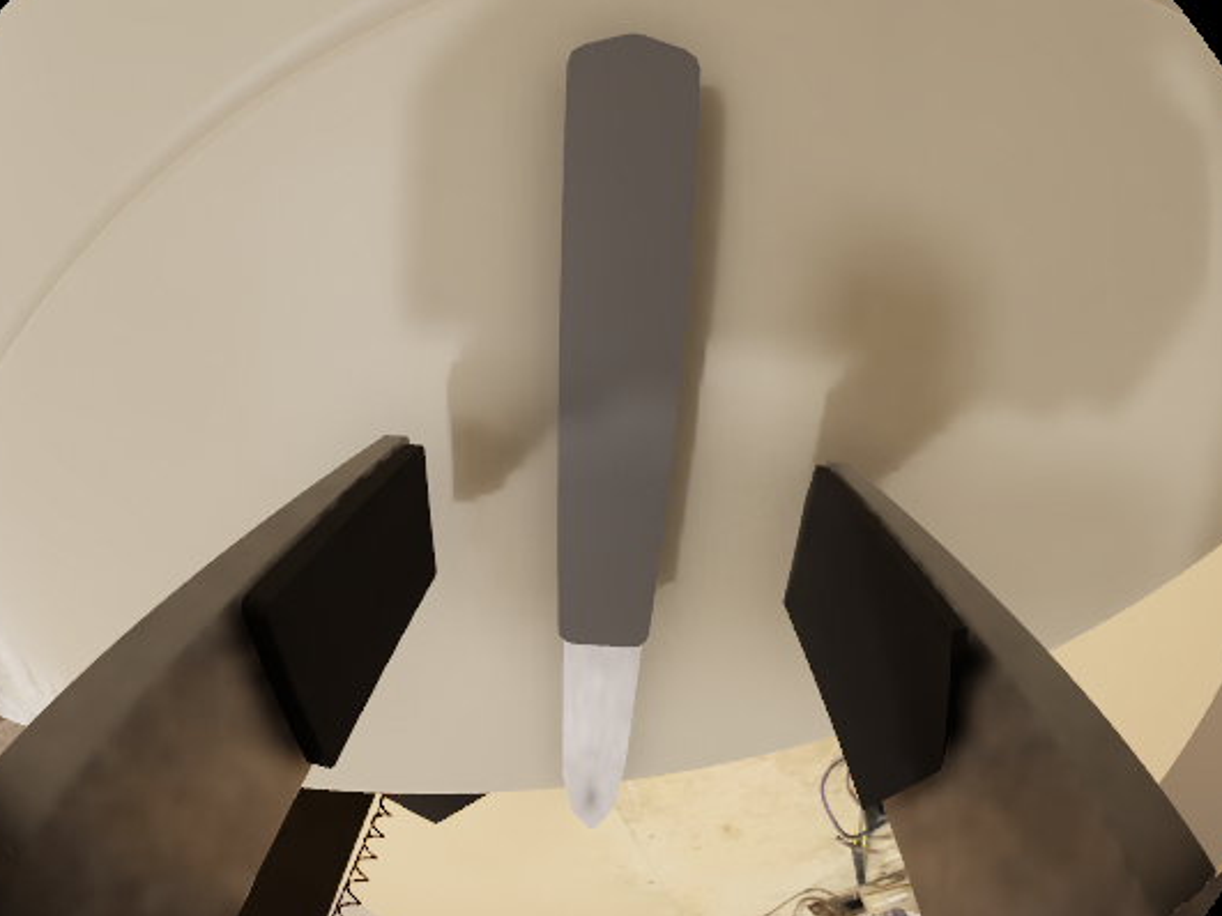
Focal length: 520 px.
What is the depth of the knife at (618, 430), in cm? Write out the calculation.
Physical span ≈ 1.6 cm
Edges: (559, 428), (674, 432)
Span in the image = √((674 - 559)² + (432 - 428)²) = 115 px
Depth = focal length · physical span / span in the image = 520 · 1.6 / 115 = 7.2 cm
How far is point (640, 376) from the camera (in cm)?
7.1
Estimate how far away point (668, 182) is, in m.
0.060
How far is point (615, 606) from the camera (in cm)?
8.6
